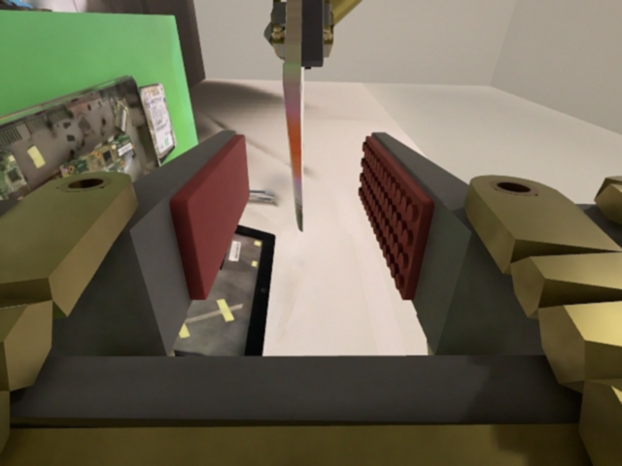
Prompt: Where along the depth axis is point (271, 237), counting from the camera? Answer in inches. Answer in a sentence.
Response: Point (271, 237) sits 20.5 inches from the camera.

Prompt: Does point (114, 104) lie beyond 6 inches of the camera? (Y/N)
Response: Y.

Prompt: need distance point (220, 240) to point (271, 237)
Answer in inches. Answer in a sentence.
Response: Going straight from point (220, 240) to point (271, 237) covers 17.8 inches.

